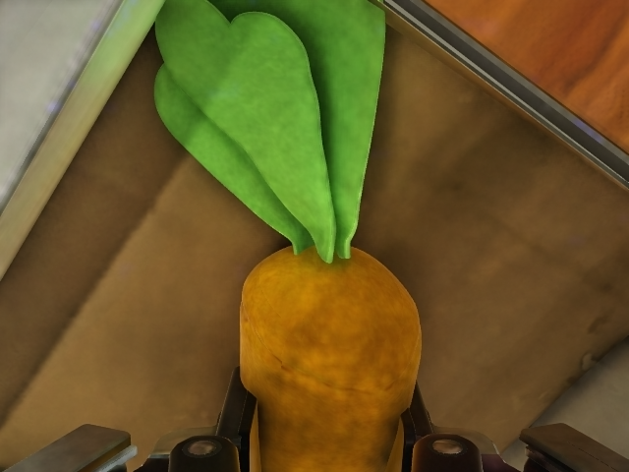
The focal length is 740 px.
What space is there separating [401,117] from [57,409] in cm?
11.1

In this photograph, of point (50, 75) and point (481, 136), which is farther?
point (481, 136)

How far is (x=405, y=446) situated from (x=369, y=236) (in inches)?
2.03

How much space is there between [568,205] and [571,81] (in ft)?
0.366

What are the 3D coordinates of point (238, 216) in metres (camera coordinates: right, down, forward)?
(-0.017, -0.004, 0.164)

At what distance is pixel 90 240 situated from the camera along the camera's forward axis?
16.4 cm

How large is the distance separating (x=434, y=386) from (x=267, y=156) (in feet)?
0.296

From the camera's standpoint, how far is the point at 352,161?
0.139 meters

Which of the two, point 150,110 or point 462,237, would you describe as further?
point 462,237

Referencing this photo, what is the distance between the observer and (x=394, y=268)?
0.177 metres

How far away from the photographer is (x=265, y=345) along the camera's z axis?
0.467 ft

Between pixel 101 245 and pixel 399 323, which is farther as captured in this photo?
pixel 101 245

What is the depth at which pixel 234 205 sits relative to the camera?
16.3cm

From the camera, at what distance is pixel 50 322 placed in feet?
0.569

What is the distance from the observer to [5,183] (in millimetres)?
85

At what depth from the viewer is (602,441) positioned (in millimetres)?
196

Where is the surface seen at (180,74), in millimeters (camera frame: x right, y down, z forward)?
(-26, -31, 142)

